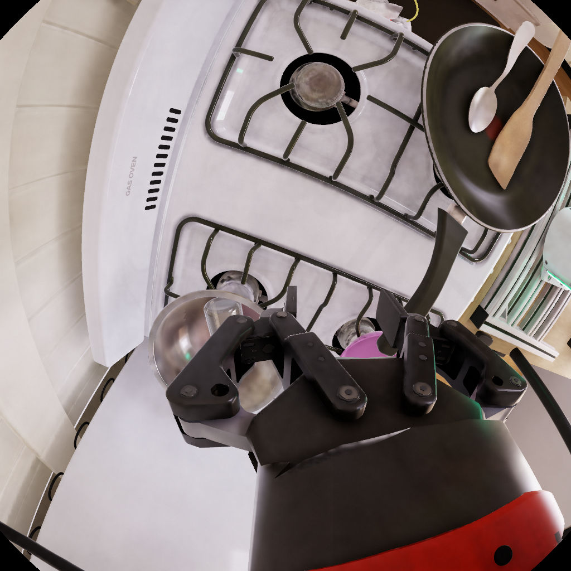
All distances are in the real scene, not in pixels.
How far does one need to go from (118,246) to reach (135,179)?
0.273 feet

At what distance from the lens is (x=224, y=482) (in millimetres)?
332

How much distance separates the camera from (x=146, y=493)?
26.1cm

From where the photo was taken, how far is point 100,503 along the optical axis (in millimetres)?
209

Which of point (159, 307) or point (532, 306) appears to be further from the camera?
point (532, 306)

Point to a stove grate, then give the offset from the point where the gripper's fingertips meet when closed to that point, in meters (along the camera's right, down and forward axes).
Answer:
[334, 183], offset (0.026, -0.134, 0.127)

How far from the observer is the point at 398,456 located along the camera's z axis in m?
0.034

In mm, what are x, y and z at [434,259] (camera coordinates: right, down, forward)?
(160, -29, 247)

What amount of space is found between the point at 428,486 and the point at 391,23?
404 mm

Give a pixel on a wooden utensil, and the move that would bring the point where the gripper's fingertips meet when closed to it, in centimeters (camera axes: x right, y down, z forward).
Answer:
(503, 151), offset (24.7, -18.1, 4.9)

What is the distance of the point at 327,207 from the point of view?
31.4cm

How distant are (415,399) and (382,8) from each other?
0.639 meters

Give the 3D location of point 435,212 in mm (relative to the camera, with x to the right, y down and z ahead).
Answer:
(222, -109, 330)

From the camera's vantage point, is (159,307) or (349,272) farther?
(159,307)

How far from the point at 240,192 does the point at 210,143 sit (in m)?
0.075

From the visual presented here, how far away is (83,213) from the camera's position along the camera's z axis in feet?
0.710

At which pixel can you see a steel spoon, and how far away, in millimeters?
(479,107), 200 millimeters

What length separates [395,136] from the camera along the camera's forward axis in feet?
0.929

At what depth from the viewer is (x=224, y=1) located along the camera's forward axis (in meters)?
0.158

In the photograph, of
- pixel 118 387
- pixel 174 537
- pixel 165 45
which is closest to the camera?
pixel 165 45
